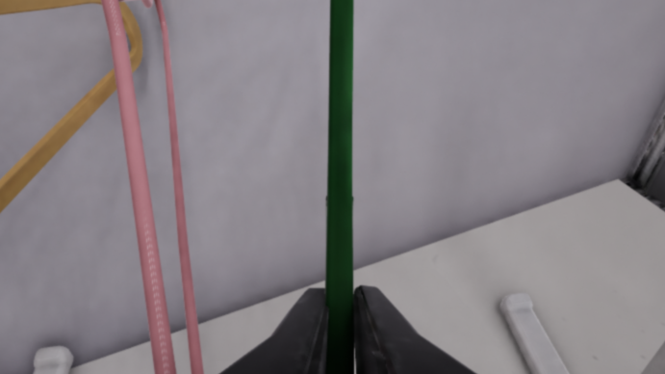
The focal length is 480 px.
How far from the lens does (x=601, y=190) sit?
74.7cm

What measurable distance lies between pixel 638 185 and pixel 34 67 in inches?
33.92

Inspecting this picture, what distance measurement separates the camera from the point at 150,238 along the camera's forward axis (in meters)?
0.111

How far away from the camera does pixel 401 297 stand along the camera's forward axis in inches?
23.26

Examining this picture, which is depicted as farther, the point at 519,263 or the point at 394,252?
the point at 394,252

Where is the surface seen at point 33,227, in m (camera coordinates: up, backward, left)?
(-0.036, -0.432, 0.271)

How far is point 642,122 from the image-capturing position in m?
0.747

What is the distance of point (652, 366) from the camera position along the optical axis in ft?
1.128

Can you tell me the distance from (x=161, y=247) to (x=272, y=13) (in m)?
0.268

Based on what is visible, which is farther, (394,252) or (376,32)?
(394,252)

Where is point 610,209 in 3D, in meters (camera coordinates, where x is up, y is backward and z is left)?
(-0.034, -0.713, -0.416)

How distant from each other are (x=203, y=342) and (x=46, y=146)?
0.341m

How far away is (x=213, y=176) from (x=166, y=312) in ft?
1.258

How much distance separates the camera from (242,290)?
0.601 meters

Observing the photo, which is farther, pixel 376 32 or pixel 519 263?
pixel 519 263

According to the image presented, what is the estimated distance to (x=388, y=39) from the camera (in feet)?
1.527

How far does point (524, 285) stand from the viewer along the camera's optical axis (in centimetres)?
60.5
